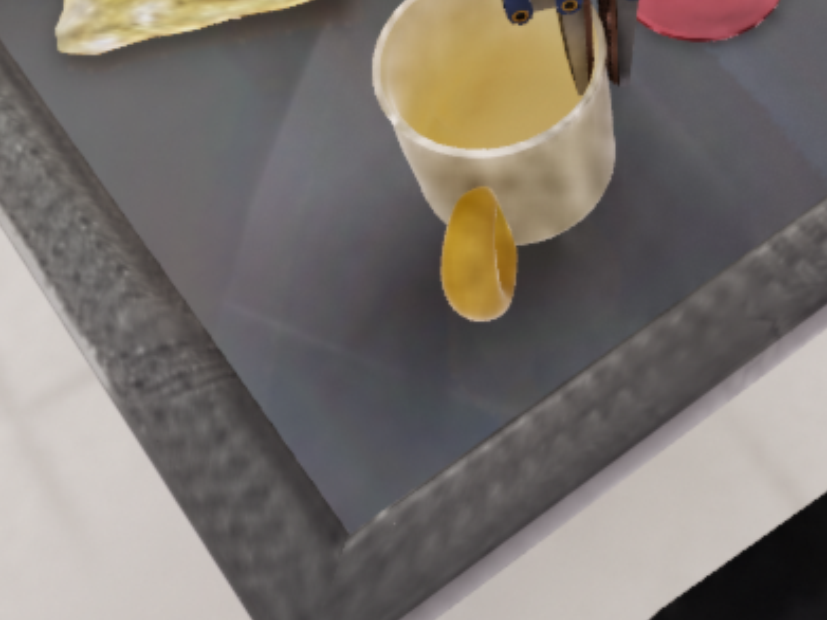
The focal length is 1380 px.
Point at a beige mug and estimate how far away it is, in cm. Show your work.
Position in the image: (449, 39)
Endpoints: (410, 166), (610, 97)
Size in the image = sqrt((610 - 410)^2 + (166 - 97)^2) = 212 px
Actual size ≈ 8.5 cm
Distance from the camera = focal length * actual size / size in the image = 1380 * 8.5 / 212 = 55.3 cm
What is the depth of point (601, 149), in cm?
56.1
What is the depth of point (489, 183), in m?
0.536
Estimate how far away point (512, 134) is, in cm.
60.7
